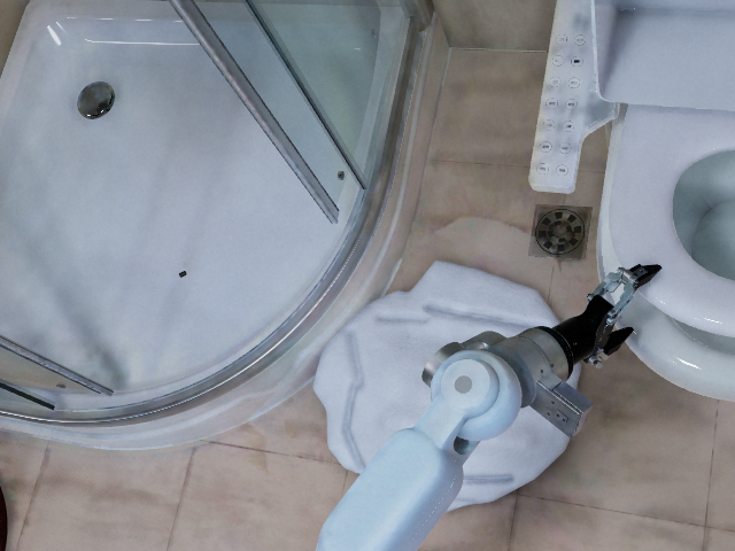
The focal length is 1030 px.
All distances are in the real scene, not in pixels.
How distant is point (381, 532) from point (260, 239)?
3.239 ft

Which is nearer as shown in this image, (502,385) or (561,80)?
(502,385)

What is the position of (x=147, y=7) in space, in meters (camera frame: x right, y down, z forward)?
(-0.454, -0.554, 2.127)

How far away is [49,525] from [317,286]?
2.311ft

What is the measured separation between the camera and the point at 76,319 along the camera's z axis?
1.973m

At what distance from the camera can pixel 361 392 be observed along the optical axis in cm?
177.6

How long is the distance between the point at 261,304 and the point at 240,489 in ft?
1.100

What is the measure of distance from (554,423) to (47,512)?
3.925 feet

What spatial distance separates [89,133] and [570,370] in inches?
52.59

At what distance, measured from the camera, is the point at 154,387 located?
1818 millimetres

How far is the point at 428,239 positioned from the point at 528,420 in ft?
1.376

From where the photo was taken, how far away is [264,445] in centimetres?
187.2

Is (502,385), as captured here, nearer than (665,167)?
Yes

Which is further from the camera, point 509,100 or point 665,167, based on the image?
point 509,100

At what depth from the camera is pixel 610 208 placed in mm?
1295

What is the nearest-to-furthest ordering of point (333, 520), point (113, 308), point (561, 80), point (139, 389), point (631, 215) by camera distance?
1. point (333, 520)
2. point (631, 215)
3. point (561, 80)
4. point (139, 389)
5. point (113, 308)

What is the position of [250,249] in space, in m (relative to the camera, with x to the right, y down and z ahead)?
(-0.218, -0.048, 1.926)

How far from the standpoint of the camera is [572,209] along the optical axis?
6.151 ft

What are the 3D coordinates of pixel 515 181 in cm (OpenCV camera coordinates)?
(27.7, -17.6, 192.7)

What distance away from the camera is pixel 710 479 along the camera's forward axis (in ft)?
5.420

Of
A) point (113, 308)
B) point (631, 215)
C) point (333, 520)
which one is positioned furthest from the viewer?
point (113, 308)

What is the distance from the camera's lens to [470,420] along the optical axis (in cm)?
105.2

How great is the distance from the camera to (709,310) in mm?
1168
